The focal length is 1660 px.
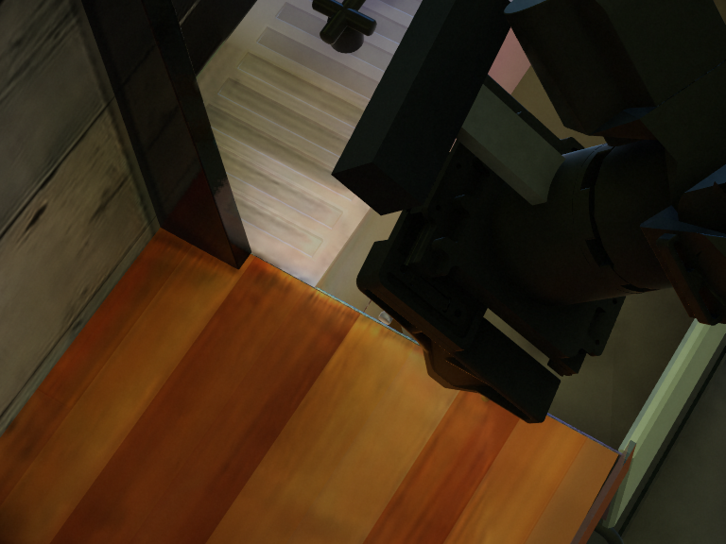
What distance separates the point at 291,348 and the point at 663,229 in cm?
29.0

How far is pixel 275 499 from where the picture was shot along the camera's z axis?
0.74 meters

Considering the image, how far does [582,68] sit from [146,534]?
0.32 metres

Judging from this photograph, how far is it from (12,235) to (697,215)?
299mm

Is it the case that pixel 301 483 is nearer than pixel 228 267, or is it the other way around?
pixel 301 483

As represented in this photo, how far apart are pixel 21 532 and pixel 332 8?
11.66 inches

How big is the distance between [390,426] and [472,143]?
201 millimetres

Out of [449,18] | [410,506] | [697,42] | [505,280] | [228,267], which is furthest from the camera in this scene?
[228,267]

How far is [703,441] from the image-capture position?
1312 millimetres

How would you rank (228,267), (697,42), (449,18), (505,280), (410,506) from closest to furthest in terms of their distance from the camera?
(697,42) → (449,18) → (505,280) → (410,506) → (228,267)

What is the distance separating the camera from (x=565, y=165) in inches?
24.03

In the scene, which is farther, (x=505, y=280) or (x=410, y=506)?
(x=410, y=506)

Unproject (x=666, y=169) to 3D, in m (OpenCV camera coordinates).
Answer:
(0.102, -0.035, 0.559)

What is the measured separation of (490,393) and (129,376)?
0.18 metres

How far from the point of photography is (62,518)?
744mm

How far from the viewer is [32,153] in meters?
0.66

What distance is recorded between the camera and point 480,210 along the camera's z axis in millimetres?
630

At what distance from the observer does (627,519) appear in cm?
119.9

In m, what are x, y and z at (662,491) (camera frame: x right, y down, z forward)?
(0.234, 0.172, 1.296)

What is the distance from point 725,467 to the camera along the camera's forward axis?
1302 mm

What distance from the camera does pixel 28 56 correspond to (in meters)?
0.62

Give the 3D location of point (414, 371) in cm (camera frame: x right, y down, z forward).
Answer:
(2.4, 4.6, 76.7)

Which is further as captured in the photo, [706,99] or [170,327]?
[170,327]
